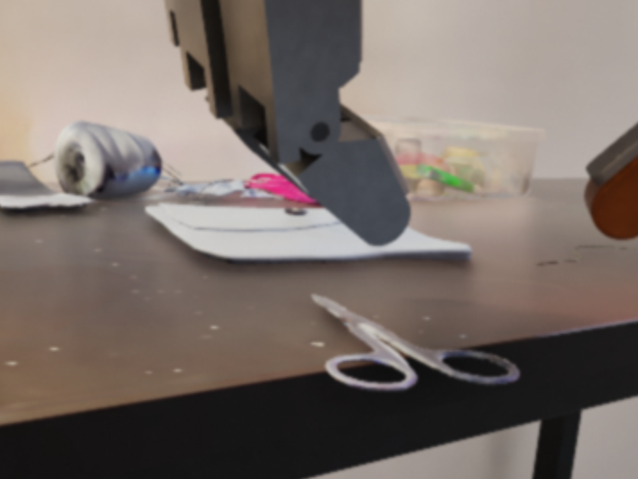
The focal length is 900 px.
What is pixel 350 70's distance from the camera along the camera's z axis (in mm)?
213

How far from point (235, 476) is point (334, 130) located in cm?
11.6

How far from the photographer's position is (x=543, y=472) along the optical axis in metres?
0.937

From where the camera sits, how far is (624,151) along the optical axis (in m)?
0.226

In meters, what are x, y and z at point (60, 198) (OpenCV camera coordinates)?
(-0.140, -0.022, 0.488)

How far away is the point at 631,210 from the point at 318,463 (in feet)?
0.426

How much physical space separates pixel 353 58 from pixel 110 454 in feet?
0.364

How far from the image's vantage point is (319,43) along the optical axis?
206 millimetres

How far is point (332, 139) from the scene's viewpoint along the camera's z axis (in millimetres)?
219

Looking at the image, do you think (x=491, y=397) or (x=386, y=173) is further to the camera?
(x=491, y=397)

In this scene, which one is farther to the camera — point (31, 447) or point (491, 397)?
point (491, 397)

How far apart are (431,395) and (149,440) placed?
0.098 metres

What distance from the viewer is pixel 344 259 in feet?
1.315

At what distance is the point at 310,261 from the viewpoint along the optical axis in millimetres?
395

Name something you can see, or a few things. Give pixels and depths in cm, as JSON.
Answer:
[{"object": "small silver scissors", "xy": [364, 327], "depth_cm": 29.0}, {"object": "rolled cloth", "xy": [113, 162], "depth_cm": 52.7}, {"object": "clear plastic box", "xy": [477, 173], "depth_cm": 66.7}, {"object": "fabric scrap", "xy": [17, 192], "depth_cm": 50.2}, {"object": "white pouch", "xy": [275, 237], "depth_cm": 43.6}]

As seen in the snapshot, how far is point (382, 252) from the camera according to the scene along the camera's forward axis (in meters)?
0.414

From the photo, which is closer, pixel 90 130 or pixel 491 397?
pixel 491 397

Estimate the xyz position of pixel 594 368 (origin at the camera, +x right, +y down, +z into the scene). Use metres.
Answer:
(0.102, 0.048, 0.331)
